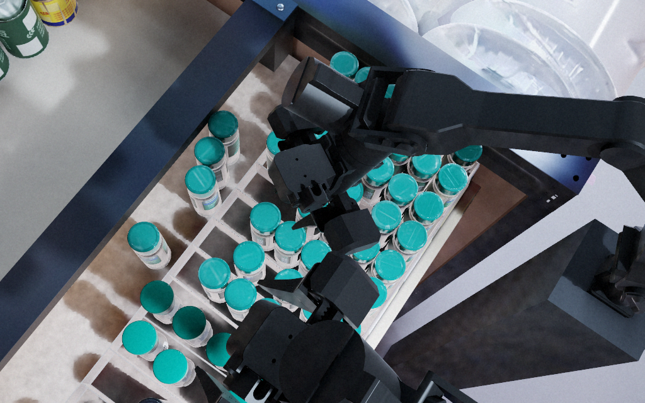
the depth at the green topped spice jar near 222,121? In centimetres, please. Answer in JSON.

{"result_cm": 95.4}

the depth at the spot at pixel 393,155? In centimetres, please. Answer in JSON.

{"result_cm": 95.6}

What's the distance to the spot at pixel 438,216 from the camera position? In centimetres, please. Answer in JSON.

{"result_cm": 93.1}

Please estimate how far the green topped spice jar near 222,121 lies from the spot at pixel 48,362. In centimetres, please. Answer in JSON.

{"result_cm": 41.0}

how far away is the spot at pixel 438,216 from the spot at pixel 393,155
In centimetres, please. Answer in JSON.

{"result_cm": 10.4}

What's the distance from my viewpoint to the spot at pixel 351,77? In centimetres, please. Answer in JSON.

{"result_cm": 99.3}

